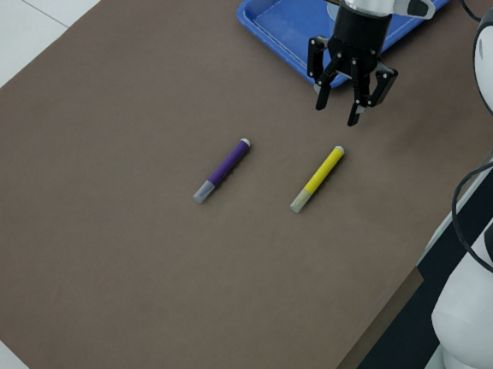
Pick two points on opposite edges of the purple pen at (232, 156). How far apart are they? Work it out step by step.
True size ≈ 9.3 cm
Edge pixels: (211, 182), (247, 140)
Apparent size = √((247 − 211)² + (182 − 140)²) = 55 px
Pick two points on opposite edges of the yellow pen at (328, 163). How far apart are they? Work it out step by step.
True size ≈ 9.1 cm
Edge pixels: (308, 191), (341, 147)
Apparent size = √((341 − 308)² + (191 − 147)²) = 55 px
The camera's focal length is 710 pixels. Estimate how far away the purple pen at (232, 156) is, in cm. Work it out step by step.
Distance from the camera = focal length × true size / apparent size = 710 × 9.3 / 55 = 120.1 cm
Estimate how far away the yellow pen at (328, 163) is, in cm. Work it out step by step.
Distance from the camera = focal length × true size / apparent size = 710 × 9.1 / 55 = 117.5 cm
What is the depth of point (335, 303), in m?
1.01
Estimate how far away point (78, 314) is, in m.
1.04
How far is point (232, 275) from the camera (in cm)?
104.5
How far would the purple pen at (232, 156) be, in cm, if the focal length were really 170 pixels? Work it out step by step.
Distance from the camera = focal length × true size / apparent size = 170 × 9.3 / 55 = 28.7 cm
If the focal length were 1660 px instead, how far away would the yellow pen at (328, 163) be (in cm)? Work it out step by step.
Distance from the camera = focal length × true size / apparent size = 1660 × 9.1 / 55 = 274.7 cm
